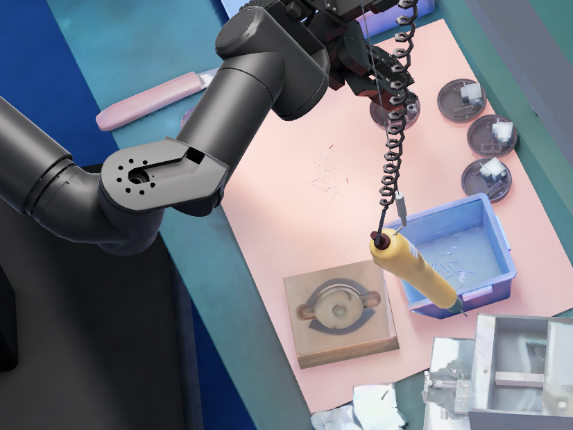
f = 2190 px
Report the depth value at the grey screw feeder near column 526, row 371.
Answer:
2.54 m
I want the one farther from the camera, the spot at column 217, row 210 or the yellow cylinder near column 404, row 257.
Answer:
the spot at column 217, row 210
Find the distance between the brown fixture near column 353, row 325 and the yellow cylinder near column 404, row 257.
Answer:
0.32 m
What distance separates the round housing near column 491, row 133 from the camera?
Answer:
2.82 m
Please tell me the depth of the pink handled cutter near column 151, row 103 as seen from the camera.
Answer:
2.91 m
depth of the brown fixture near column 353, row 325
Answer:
2.67 m
